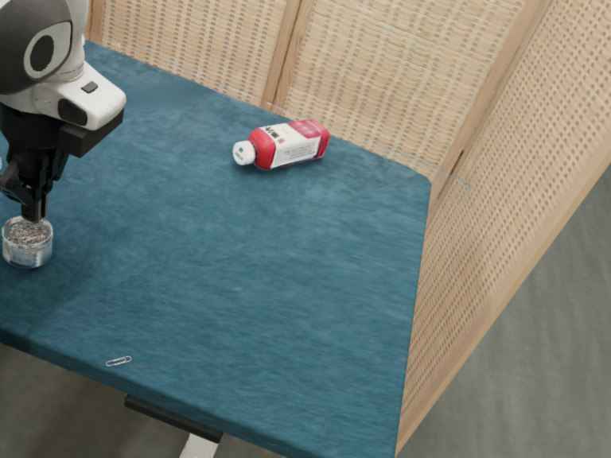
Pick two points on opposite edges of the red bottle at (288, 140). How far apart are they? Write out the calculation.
Physical size ≈ 7.4 cm
Edge pixels: (285, 123), (294, 163)
Apparent size = sqrt((294 - 285)^2 + (163 - 123)^2) = 41 px
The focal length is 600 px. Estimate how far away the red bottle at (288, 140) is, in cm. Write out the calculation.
Distance = focal length * physical size / apparent size = 600 * 7.4 / 41 = 108.3 cm
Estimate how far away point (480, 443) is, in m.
1.690
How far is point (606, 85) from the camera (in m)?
0.973
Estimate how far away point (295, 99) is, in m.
1.581
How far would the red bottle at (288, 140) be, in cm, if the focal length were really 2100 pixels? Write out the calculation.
Distance = focal length * physical size / apparent size = 2100 * 7.4 / 41 = 379.0 cm
